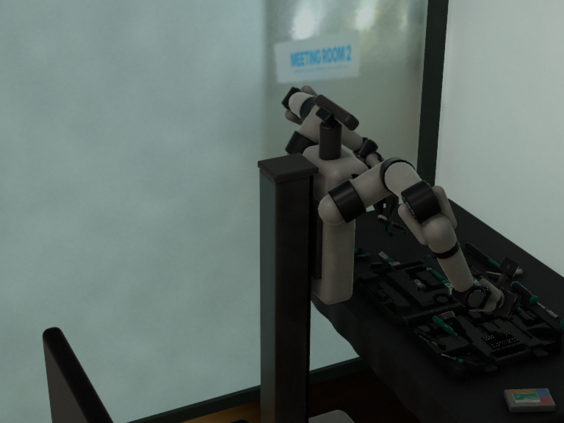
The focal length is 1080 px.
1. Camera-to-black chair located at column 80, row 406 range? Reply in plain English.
The black chair located at column 80, row 406 sits about 239 centimetres away.
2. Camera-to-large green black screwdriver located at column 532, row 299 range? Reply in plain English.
The large green black screwdriver located at column 532, row 299 sits about 312 centimetres away.
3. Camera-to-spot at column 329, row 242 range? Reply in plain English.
The spot at column 329, row 242 sits about 288 centimetres away.
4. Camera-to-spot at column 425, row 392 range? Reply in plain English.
The spot at column 425, row 392 sits about 277 centimetres away.
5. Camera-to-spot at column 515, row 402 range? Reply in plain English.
The spot at column 515, row 402 sits about 268 centimetres away.
